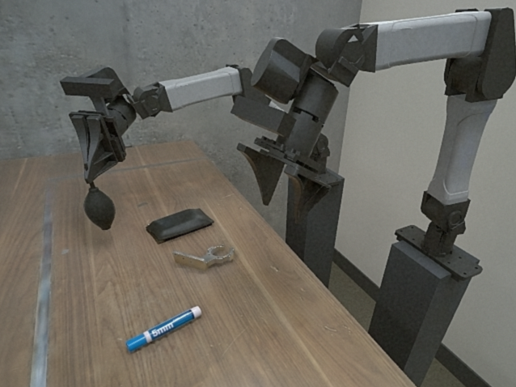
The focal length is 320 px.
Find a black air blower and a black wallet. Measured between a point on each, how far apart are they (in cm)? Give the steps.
Black air blower: at (95, 202), depth ~ 62.5 cm
Black wallet: at (169, 232), depth ~ 72.6 cm
Gap in the image plane ~ 12.3 cm
Depth gap = 72.6 - 62.5 = 10.1 cm
Straight-line distance = sqrt(gap in the image plane**2 + depth gap**2) = sqrt(12.3**2 + 10.1**2) = 15.9 cm
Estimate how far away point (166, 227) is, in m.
0.73
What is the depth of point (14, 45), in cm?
94.7
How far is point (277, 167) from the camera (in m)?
0.54
